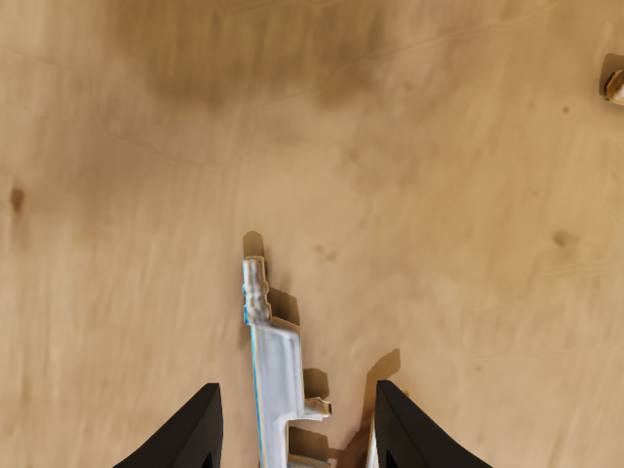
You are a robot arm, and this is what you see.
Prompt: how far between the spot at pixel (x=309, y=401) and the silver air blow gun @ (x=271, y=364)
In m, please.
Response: About 0.029 m

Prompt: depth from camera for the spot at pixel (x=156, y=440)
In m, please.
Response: About 0.082 m

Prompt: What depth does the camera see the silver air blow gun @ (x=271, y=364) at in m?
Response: About 0.199 m

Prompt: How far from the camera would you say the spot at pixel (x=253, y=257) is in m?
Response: About 0.199 m

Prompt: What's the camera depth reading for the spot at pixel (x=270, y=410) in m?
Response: About 0.201 m

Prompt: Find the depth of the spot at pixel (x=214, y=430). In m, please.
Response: About 0.106 m

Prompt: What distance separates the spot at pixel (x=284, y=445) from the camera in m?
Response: About 0.204 m

